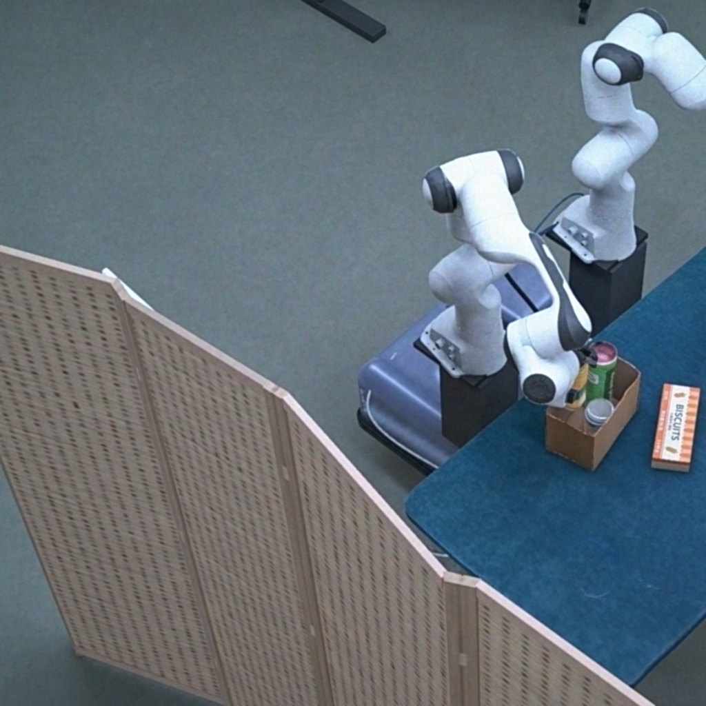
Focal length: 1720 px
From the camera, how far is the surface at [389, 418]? 4.69 m
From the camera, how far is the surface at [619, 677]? 3.68 m
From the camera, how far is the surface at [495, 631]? 2.77 m
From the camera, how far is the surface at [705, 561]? 3.84 m
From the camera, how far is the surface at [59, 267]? 3.18 m
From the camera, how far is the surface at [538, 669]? 2.74 m
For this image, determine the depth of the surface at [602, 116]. 4.06 m
